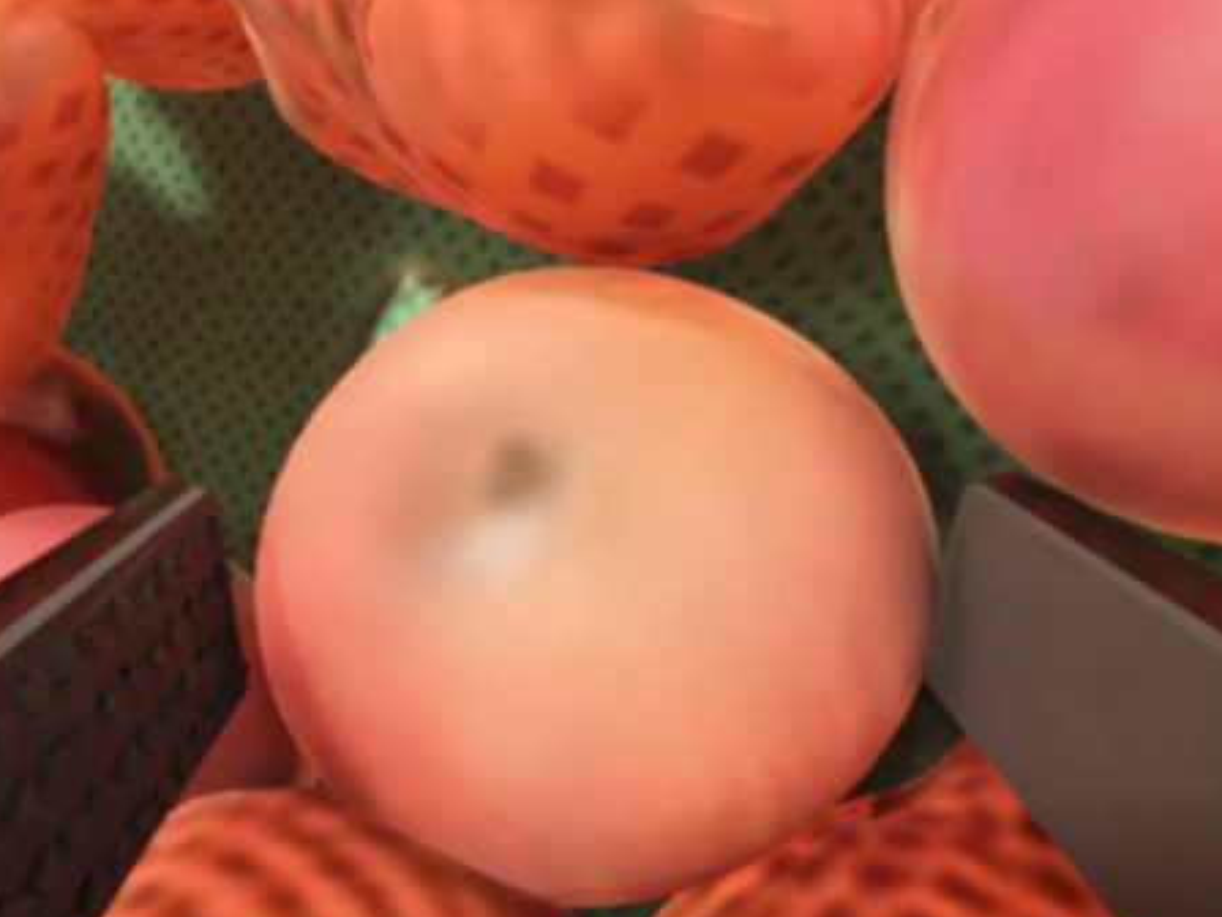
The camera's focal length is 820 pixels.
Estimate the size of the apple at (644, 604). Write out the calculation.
Physical size ≈ 7.1 cm
Endpoints: (303, 433), (894, 729)
Apparent size = √((894 − 303)² + (729 − 433)²) = 661 px
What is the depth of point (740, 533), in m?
0.08
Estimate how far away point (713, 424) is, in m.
0.08
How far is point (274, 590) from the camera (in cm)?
8.9
